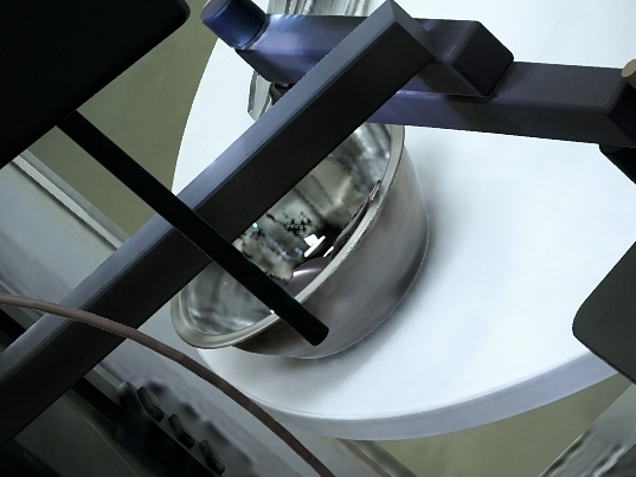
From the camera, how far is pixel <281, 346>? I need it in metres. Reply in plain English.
That's 2.14 m.
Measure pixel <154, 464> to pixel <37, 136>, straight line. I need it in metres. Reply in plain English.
Around 1.49 m, point to point.
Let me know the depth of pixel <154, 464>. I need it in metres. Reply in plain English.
The depth is 2.83 m.
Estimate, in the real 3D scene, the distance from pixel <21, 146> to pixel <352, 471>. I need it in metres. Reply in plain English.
roughly 1.72 m
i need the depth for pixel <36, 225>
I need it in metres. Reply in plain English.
2.88 m or so.
